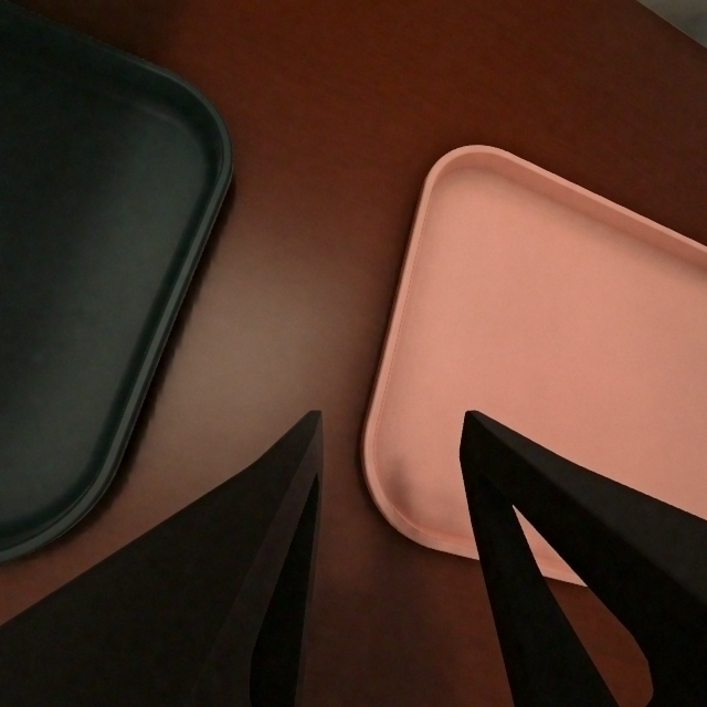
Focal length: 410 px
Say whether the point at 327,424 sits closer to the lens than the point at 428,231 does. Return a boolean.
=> true
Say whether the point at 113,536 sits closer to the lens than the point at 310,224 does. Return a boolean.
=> true
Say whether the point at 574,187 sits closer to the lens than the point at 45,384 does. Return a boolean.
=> false
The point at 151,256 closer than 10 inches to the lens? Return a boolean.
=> true
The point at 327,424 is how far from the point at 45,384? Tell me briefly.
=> Approximately 3.6 inches.
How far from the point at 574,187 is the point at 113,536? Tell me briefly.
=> 9.1 inches
